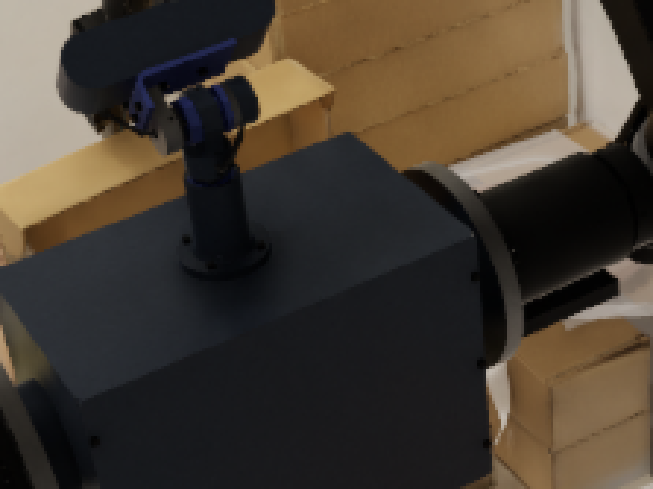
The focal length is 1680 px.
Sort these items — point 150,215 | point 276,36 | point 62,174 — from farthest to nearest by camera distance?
point 276,36, point 62,174, point 150,215

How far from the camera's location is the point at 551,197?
1299mm

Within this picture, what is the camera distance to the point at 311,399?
1.176m

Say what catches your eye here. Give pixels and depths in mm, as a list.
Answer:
- stacked box (481,42): 1945 mm

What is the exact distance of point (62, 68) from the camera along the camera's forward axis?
43.23 inches

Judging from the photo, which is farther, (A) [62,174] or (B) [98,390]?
(A) [62,174]

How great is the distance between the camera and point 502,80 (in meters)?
1.984

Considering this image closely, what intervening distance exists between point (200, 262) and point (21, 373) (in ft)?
0.549

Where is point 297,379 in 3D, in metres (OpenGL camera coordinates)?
(-0.020, -0.093, -1.160)

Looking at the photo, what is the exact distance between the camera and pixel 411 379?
47.85 inches

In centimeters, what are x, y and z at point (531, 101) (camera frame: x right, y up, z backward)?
(24.2, 17.0, -202.1)

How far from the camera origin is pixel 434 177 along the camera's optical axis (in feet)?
4.151

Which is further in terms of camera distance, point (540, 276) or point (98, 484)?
point (540, 276)

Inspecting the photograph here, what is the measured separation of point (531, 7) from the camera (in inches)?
77.03

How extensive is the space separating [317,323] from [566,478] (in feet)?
2.163

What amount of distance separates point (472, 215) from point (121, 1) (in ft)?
1.373

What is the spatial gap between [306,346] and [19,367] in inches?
8.99

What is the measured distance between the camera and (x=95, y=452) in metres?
1.100
